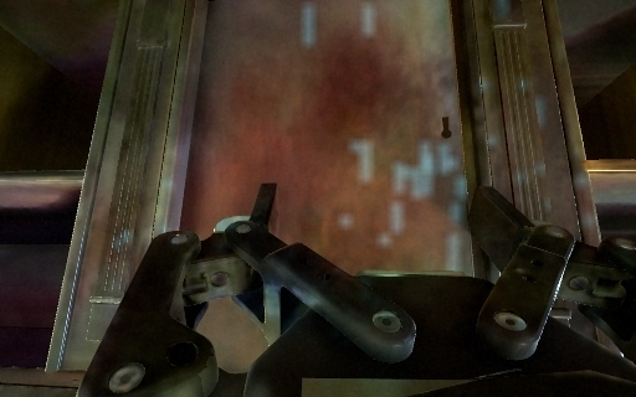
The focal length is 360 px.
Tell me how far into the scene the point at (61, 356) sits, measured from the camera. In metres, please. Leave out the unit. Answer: 0.172
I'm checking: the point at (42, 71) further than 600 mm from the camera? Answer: No
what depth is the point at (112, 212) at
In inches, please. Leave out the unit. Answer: 7.4
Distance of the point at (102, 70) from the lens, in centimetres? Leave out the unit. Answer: 31.6
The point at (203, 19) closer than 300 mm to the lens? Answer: Yes
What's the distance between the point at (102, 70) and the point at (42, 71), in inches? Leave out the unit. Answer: 1.7
